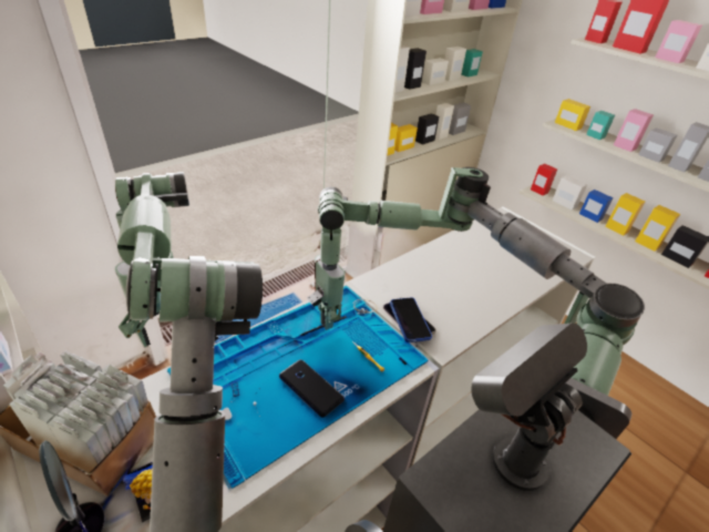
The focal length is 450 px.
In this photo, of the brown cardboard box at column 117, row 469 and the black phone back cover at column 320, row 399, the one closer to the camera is the brown cardboard box.
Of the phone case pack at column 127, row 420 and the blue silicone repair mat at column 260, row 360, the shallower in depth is the phone case pack.
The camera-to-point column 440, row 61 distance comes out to 92.2 in.
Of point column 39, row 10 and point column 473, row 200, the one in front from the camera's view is point column 473, row 200.
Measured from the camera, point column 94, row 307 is 77.8 in away.
